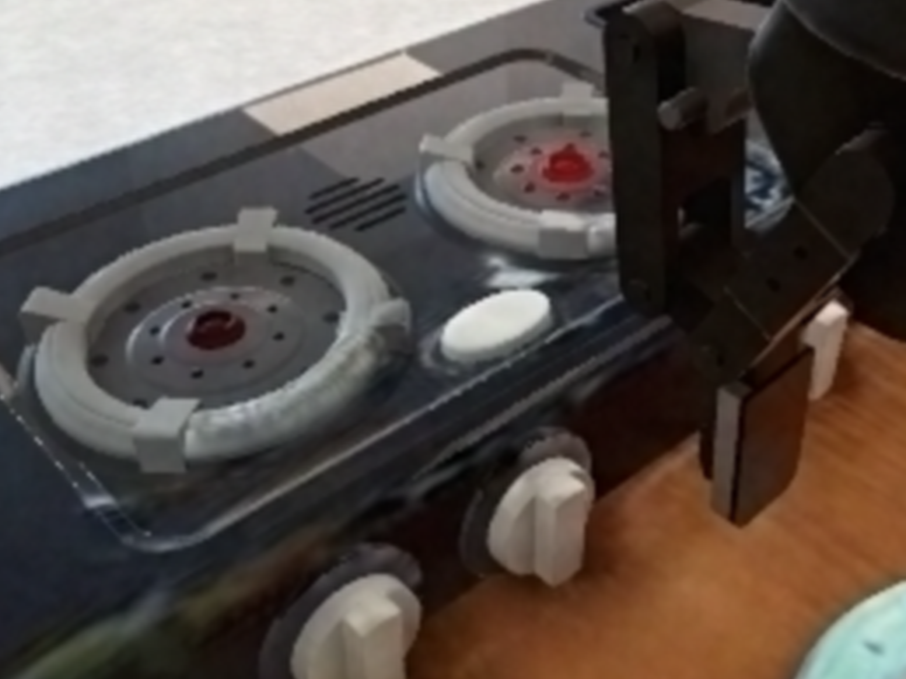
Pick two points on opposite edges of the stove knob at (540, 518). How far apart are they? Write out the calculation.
Physical span ~ 2.0 cm
Opposite edges: (496, 510), (583, 527)
Apparent span = sqrt((583 - 496)**2 + (527 - 510)**2) = 89 px
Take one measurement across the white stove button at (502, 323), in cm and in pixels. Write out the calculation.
Physical span ~ 2.8 cm
Opposite edges: (441, 344), (548, 308)
Apparent span = sqrt((548 - 441)**2 + (344 - 308)**2) = 113 px
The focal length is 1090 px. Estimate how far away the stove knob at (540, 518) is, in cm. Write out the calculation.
Depth = focal length * physical span / apparent span = 1090 * 2.0 / 89 = 24.5 cm
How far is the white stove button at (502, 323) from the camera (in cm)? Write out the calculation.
Depth = focal length * physical span / apparent span = 1090 * 2.8 / 113 = 27.0 cm
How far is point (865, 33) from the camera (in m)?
0.12
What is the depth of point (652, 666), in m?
0.23
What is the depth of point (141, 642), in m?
0.19
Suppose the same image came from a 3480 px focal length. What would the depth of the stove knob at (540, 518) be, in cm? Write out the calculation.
Depth = focal length * physical span / apparent span = 3480 * 2.0 / 89 = 78.2 cm
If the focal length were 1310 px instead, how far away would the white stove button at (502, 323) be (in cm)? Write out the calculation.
Depth = focal length * physical span / apparent span = 1310 * 2.8 / 113 = 32.5 cm
